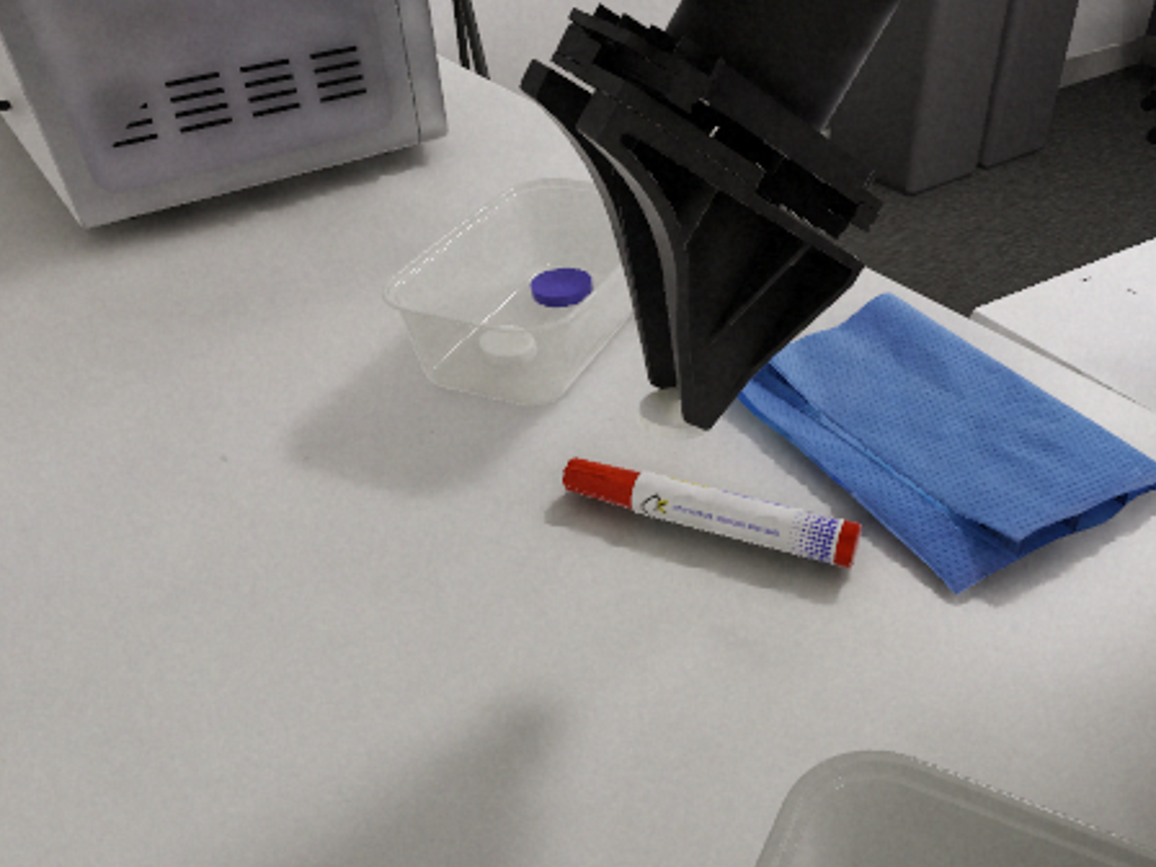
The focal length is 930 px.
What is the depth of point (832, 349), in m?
0.515
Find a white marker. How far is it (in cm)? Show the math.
Pixel: (697, 499)
Endpoints: (632, 491), (859, 546)
Size in the image = sqrt((859 - 632)^2 + (546 - 491)^2) = 234 px
Actual size: about 10.0 cm
Distance = focal length * actual size / size in the image = 930 * 10.0 / 234 = 39.7 cm
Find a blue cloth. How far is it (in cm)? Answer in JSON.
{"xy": [932, 403], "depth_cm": 47.3}
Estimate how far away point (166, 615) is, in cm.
38.0
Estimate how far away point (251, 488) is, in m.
0.442
